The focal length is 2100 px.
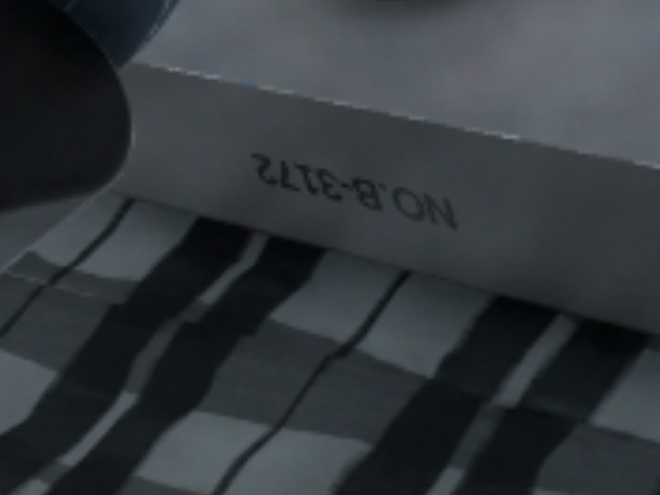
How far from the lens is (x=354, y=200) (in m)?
0.335

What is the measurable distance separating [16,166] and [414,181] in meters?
0.203

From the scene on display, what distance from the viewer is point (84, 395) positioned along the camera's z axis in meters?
0.341

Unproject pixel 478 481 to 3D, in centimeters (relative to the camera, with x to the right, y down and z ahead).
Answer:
(2.1, 3.3, 30.3)

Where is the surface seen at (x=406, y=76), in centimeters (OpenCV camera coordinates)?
(1.4, -3.1, 38.2)

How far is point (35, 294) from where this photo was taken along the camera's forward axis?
36.1 cm

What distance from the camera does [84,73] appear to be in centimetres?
13.1

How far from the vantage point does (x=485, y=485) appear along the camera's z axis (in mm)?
302

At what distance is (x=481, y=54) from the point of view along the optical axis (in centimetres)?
38.2

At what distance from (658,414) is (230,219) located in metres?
0.088

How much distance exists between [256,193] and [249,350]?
0.095 feet

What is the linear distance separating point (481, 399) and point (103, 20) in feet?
0.609

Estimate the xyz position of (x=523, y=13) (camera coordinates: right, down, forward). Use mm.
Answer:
(36, -43, 390)

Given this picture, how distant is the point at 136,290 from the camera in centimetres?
35.3

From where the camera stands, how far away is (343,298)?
34.2cm

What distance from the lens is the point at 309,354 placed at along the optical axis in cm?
33.1
